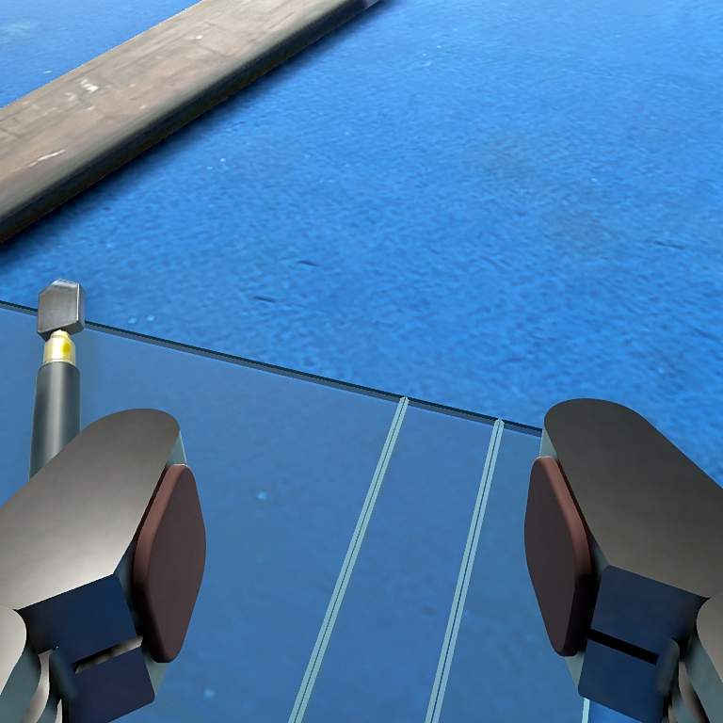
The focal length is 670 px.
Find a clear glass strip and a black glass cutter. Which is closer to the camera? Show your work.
Clear glass strip: pixel (403, 638), depth ≈ 17.5 cm
Black glass cutter: pixel (60, 316), depth ≈ 24.0 cm
Comparison: 17.5 < 24.0
Closer to the camera: clear glass strip
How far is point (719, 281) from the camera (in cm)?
26.0
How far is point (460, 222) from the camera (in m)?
0.286
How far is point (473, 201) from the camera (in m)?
0.294
